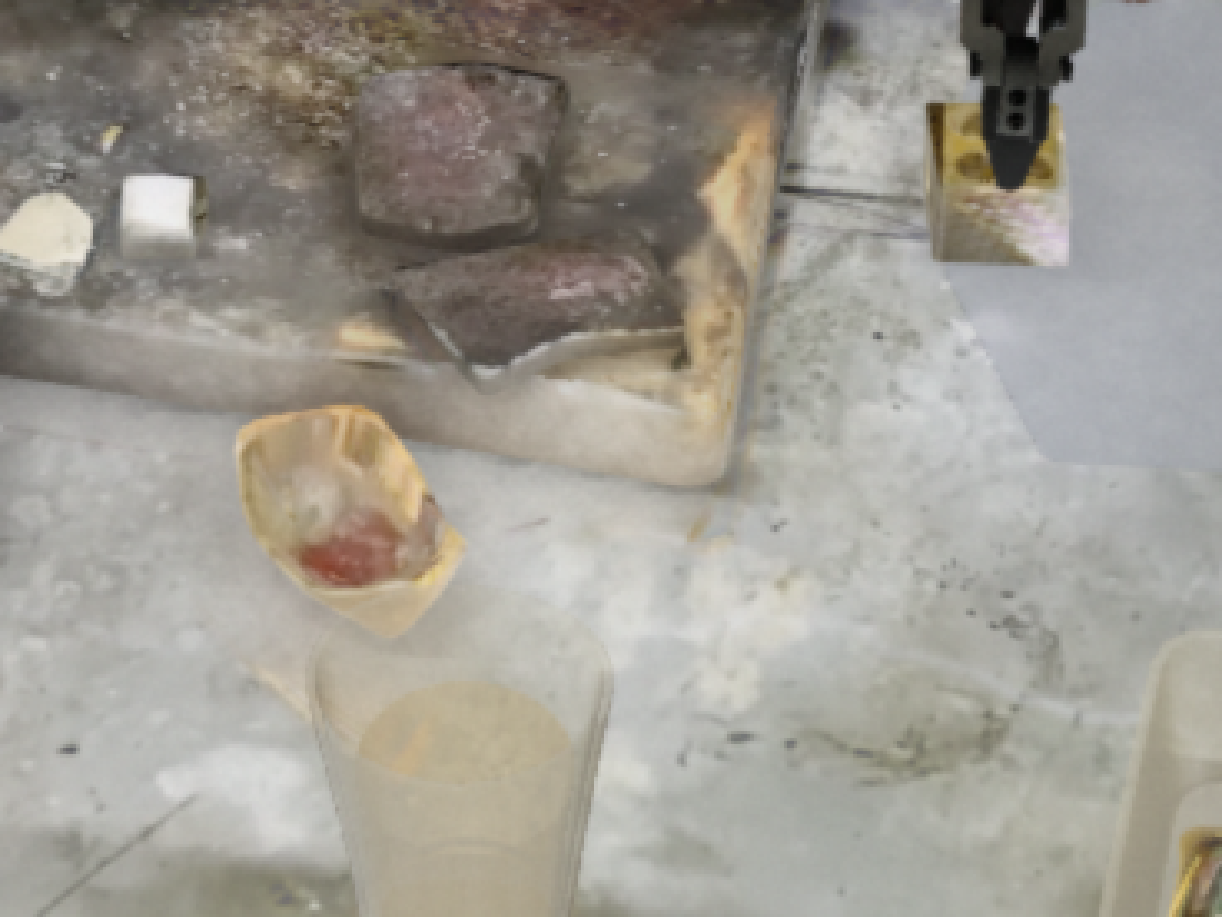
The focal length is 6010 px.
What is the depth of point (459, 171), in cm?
185.8
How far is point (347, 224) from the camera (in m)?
1.86
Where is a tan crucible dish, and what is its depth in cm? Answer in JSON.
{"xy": [360, 493], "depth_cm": 180.3}
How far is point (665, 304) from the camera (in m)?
1.81
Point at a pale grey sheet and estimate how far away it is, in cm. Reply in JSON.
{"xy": [1147, 340], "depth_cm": 186.1}
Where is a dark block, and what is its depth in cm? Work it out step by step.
Pixel: (589, 297)
Opposite edges: (428, 334), (667, 286)
Apparent span = √((667 - 428)² + (334 - 286)²) = 244 px
Real span ≈ 7.4 cm
Distance = focal length × real span / apparent span = 6010 × 7.4 / 244 = 182.3 cm
